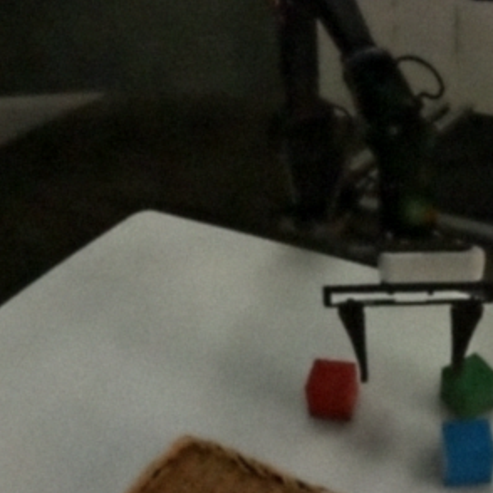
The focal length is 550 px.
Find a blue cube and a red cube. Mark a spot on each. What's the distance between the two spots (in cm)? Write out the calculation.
Blue cube: pixel (470, 465), depth ≈ 51.2 cm
Red cube: pixel (337, 386), depth ≈ 60.0 cm
Offset in the image plane ≈ 14.6 cm
Depth offset = 60.0 − 51.2 = 8.8 cm
Total distance = √(offset in the image plane² + depth offset²) = √(14.6² + 8.8²) = 17.0 cm
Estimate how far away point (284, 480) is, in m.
0.485
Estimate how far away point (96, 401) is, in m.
0.683
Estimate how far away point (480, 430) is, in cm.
53.1
